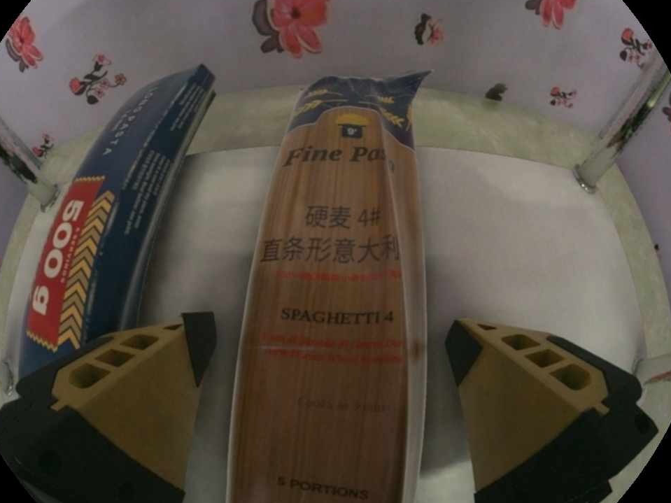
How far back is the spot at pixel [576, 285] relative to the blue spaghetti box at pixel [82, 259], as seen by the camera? 37 millimetres
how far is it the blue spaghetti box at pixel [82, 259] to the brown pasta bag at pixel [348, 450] 119 millimetres
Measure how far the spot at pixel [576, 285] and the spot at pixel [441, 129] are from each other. 225 millimetres
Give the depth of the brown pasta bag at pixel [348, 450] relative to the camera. 62 millimetres
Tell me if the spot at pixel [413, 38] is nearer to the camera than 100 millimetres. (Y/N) N
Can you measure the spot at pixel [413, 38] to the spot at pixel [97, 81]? 434 millimetres
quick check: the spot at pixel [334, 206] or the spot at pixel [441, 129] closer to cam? the spot at pixel [334, 206]
